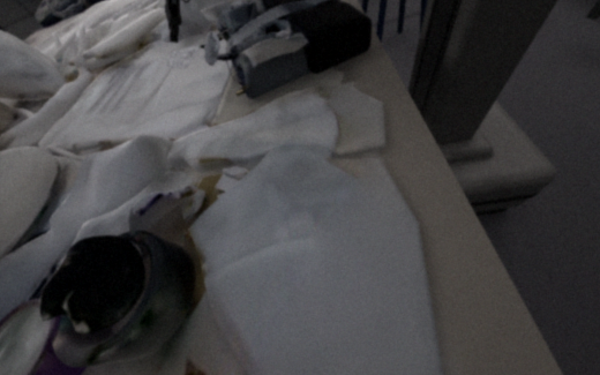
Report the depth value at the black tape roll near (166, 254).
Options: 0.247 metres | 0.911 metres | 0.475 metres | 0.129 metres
0.247 metres
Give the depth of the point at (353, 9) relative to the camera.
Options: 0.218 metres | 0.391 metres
0.391 metres
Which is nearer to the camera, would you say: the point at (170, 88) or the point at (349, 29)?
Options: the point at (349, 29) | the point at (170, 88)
the point at (349, 29)
